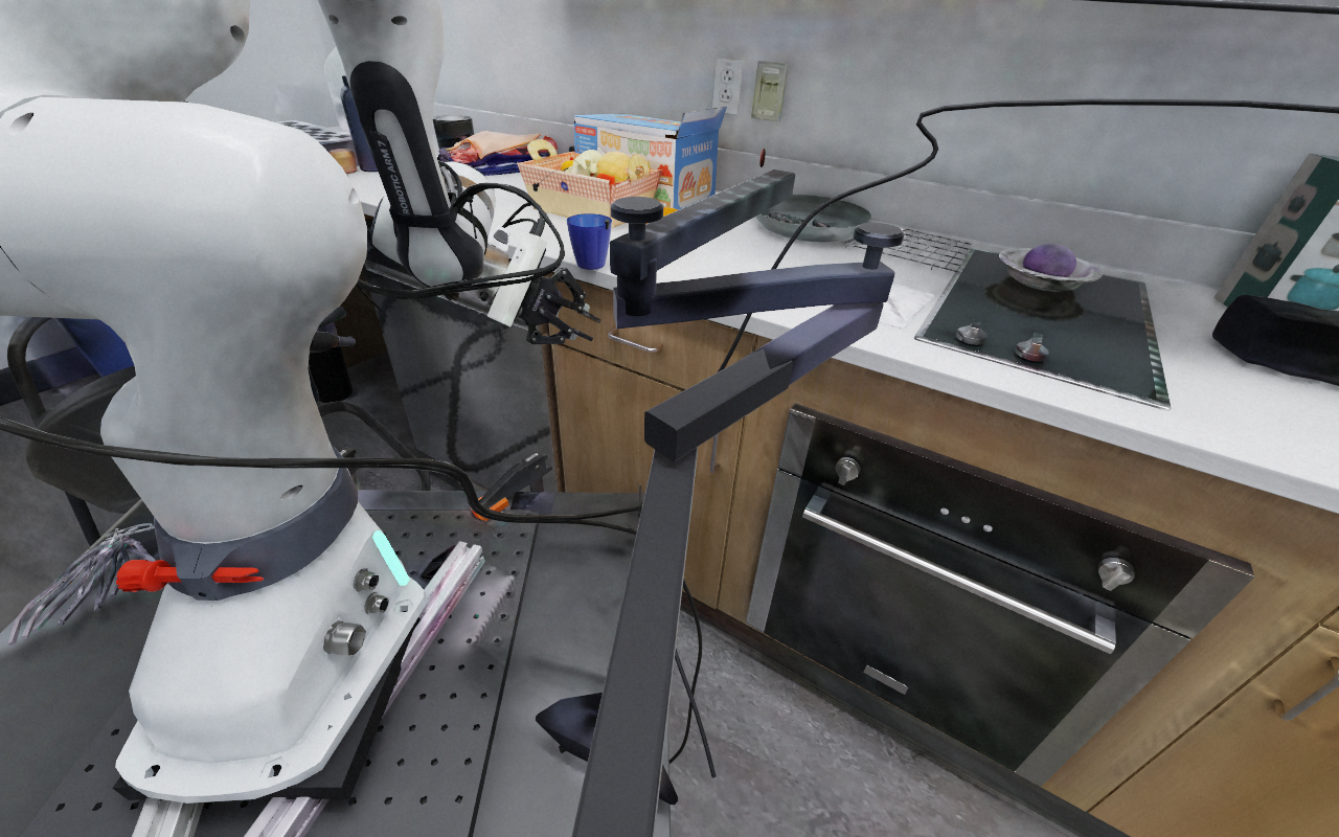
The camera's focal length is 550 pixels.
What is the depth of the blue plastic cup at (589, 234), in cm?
101.2
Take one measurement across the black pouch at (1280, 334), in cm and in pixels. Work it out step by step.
True span ≈ 10.3 cm
Endpoints: (1273, 369), (1287, 301)
Span in pixels = sqrt((1287 - 1273)^2 + (369 - 301)^2) = 69 px
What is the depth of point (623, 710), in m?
0.18
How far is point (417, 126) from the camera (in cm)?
56.3
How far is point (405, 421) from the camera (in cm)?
204.6
